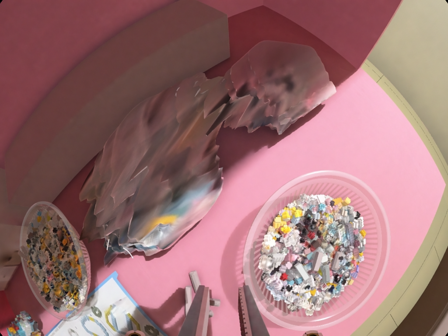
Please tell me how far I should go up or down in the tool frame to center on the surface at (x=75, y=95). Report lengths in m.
Up 0.18 m.
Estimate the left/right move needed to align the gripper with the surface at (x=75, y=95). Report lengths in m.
Left 0.18 m.
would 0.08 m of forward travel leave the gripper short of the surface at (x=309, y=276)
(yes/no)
No.
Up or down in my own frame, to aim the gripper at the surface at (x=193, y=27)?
Up.
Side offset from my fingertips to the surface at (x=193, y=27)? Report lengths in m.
Left 0.04 m.
